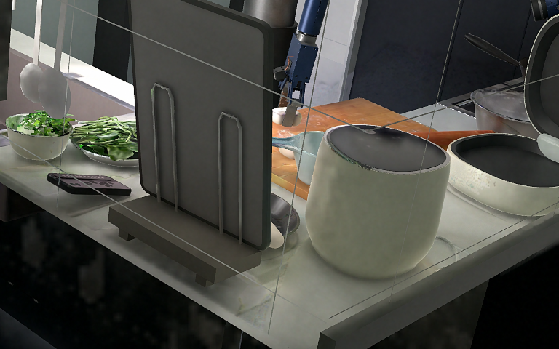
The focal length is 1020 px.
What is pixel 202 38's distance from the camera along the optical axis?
5.276ft

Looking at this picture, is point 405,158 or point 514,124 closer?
point 405,158

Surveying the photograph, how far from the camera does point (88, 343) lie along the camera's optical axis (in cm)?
274.4

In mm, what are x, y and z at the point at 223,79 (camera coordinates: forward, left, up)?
(1618, 89, 150)

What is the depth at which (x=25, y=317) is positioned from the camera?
9.560 feet

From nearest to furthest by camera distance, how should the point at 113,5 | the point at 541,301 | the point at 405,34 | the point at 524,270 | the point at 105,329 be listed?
the point at 524,270, the point at 541,301, the point at 105,329, the point at 113,5, the point at 405,34

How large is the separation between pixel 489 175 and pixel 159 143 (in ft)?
2.496

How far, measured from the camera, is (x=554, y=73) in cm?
240.3

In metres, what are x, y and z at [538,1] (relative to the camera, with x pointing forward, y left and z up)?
(2.737, -0.691, 0.464)

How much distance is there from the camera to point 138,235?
1770 millimetres

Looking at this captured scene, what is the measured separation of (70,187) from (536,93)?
3.865 feet

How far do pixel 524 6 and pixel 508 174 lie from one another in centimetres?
157.4

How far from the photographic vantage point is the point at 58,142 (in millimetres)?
2034

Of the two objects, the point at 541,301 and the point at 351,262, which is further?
the point at 541,301

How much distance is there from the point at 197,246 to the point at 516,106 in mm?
1292

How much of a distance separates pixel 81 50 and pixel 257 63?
92.81 inches

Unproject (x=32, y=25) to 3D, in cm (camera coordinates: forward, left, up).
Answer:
(357.1, 86.1, 51.9)

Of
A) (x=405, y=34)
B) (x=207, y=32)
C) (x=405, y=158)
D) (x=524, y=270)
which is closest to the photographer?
(x=207, y=32)

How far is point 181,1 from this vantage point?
1.603 m

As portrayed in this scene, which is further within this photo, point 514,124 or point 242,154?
point 514,124

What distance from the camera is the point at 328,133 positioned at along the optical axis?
1.851m

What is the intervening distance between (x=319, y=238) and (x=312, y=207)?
5.7 centimetres

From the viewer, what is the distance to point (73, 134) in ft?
6.839
